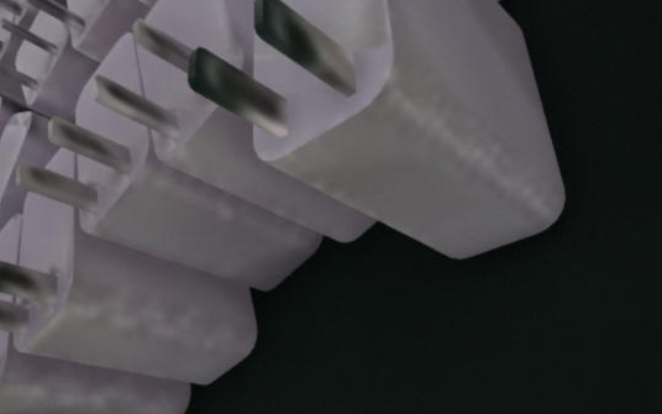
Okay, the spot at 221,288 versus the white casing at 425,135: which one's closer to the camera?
The nearer one is the white casing at 425,135.
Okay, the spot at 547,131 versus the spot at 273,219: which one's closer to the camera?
The nearer one is the spot at 547,131.
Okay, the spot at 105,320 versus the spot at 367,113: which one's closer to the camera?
The nearer one is the spot at 367,113.
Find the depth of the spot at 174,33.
Depth: 12.6 centimetres.
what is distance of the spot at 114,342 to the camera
The spot at 114,342 sits about 13.4 centimetres away.
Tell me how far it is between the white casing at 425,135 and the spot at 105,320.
Straight line: 8.1 centimetres.
